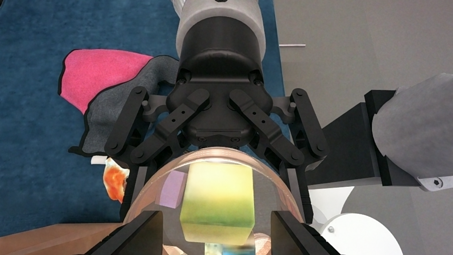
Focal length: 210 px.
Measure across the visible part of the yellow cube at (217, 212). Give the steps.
Real span ~ 4.5 cm
Edges: (215, 243), (221, 163)
Span in pixels = sqrt((221 - 215)**2 + (243 - 163)**2) = 80 px
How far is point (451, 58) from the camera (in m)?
1.299
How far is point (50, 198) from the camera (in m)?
0.345
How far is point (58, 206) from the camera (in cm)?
34.1
